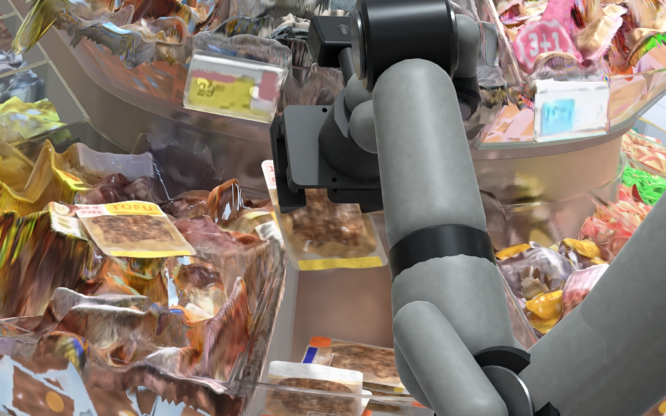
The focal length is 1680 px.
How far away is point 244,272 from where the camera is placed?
1.42 meters

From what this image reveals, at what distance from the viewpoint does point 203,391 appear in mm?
1298

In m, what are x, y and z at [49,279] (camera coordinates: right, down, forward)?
(-0.234, 0.059, 1.391)

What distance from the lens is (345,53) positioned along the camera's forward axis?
1233 millimetres

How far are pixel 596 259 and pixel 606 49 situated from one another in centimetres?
20.4

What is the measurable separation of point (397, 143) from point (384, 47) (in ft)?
0.23

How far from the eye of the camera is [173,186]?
60.08 inches

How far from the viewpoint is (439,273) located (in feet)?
3.21

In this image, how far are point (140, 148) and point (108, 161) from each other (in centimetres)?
4.5

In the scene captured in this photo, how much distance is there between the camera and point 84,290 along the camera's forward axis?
4.539ft

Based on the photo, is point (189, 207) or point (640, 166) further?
point (640, 166)

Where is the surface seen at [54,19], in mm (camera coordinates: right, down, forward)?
(-246, -166, 1485)

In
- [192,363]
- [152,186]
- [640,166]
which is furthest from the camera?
[640,166]

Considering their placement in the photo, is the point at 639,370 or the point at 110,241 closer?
the point at 639,370

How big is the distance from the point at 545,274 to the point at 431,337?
53.3 cm

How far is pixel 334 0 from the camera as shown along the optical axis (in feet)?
4.63

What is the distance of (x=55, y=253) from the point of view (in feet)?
4.51
